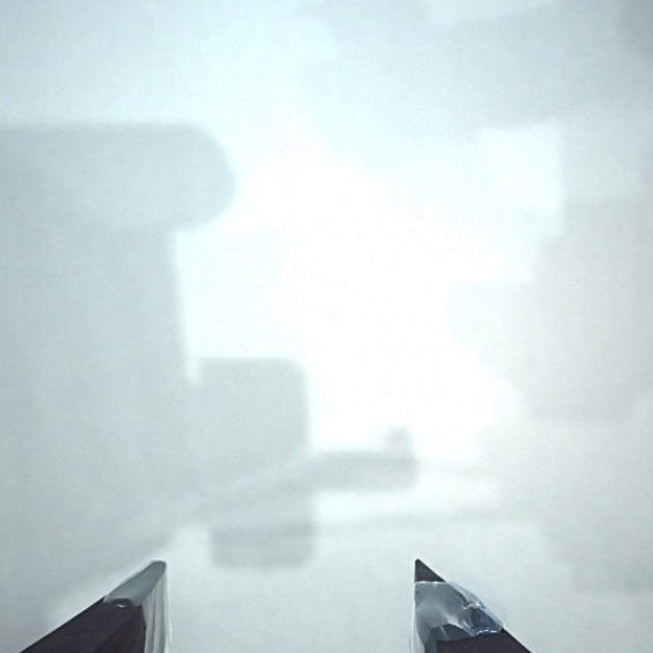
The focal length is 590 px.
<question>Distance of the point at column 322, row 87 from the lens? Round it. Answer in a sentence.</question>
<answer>The point at column 322, row 87 lies at roughly 19 centimetres from the camera.</answer>
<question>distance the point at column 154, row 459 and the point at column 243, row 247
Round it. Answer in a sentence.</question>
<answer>The point at column 243, row 247 lies at a distance from the point at column 154, row 459 of about 7 centimetres.</answer>
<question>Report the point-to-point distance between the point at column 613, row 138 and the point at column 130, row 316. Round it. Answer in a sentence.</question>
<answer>As the crow flies, the point at column 613, row 138 to the point at column 130, row 316 is 16 centimetres.</answer>
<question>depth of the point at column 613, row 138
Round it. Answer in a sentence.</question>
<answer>The z-distance from the camera to the point at column 613, row 138 is 19 centimetres.</answer>
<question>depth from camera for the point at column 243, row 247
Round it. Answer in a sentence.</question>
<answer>The point at column 243, row 247 sits 19 centimetres from the camera.</answer>
